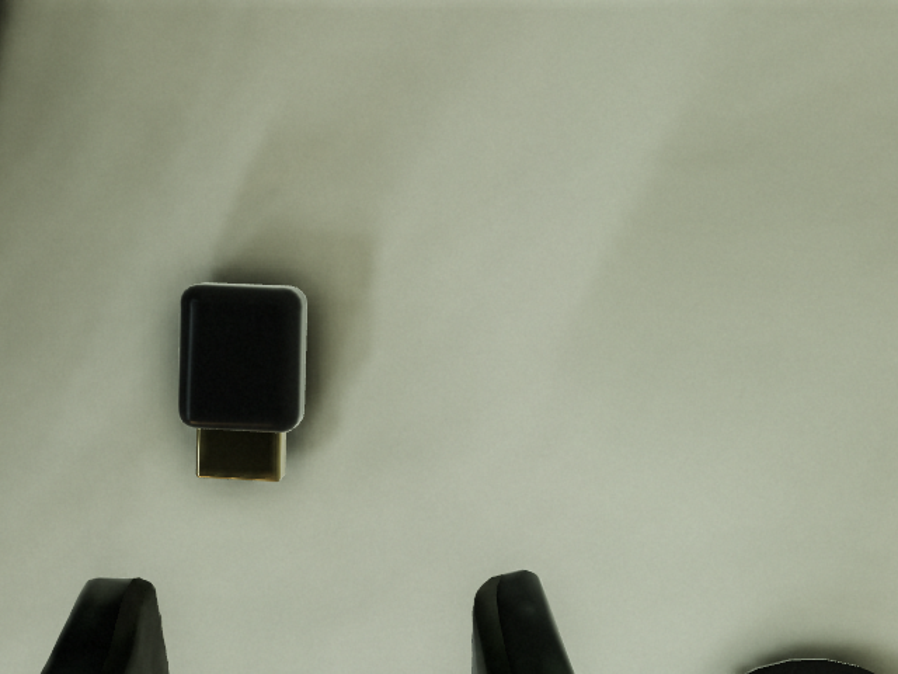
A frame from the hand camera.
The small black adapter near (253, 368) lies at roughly 15.9 cm from the camera.
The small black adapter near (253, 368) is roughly 1.7 cm across.
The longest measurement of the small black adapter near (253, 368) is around 2.7 cm.
